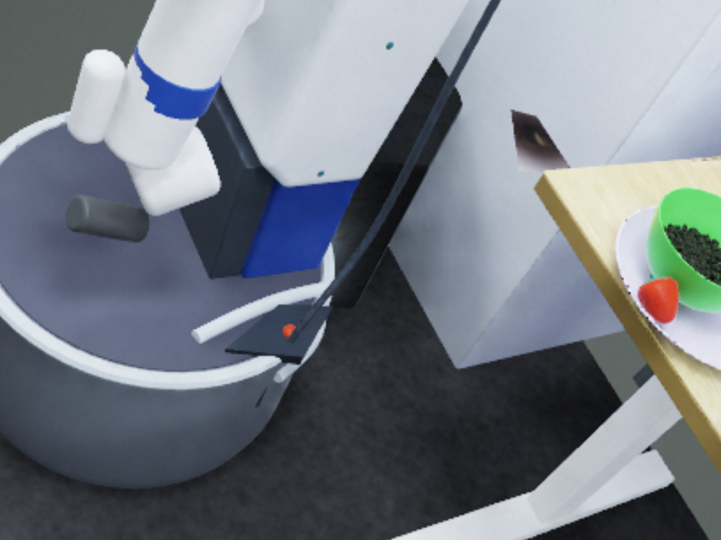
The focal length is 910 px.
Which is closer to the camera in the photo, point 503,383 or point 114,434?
point 114,434

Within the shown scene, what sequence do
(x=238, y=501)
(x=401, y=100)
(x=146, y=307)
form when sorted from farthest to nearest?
(x=238, y=501) > (x=146, y=307) > (x=401, y=100)

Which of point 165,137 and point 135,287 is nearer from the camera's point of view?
point 165,137

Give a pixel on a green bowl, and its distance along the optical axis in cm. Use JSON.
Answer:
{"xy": [714, 300], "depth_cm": 96.0}

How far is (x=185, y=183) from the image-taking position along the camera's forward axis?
1.126m

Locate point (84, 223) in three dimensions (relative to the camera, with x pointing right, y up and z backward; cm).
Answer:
(-33.7, 5.5, -113.8)

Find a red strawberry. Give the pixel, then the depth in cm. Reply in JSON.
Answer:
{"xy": [665, 307], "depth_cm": 95.3}

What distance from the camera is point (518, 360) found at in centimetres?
200.5

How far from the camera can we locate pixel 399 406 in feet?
5.956

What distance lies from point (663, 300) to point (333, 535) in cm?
85.6

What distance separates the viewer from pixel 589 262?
1.046 meters

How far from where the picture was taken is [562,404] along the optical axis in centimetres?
196.4

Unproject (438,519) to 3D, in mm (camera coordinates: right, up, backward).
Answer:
(146, -468, -1676)

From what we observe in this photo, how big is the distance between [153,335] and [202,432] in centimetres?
19.3

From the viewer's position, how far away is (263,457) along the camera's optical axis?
1.641 meters

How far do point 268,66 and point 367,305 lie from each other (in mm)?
874

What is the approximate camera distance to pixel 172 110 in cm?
101.6

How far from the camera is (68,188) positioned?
141.8 centimetres

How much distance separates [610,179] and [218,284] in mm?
604
